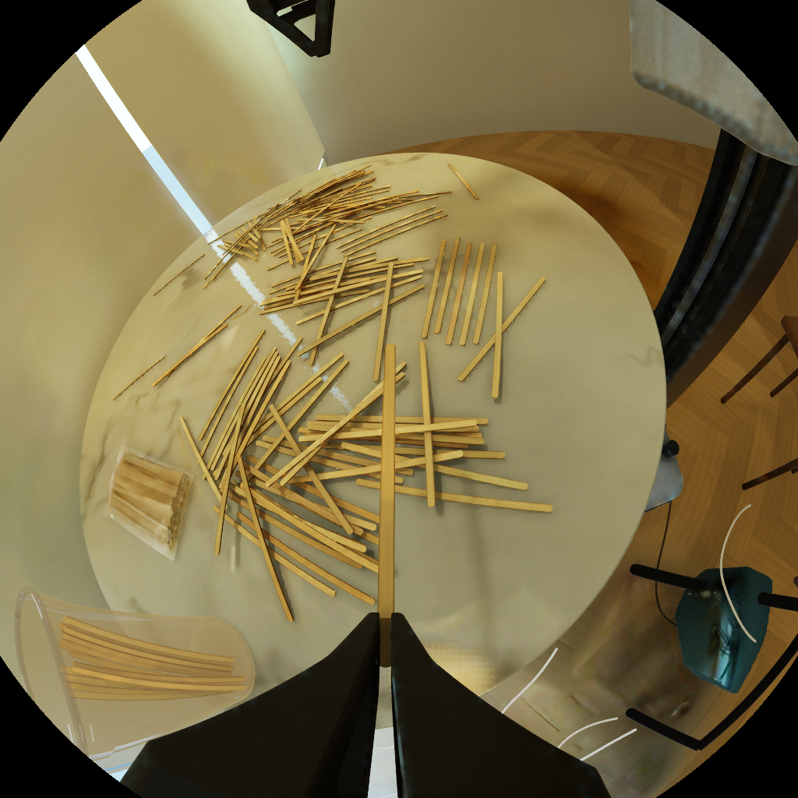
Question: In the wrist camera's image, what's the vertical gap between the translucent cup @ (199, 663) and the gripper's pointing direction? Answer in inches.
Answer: down by 3.8

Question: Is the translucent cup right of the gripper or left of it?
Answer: left

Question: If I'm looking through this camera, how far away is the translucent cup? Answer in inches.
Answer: 5.0

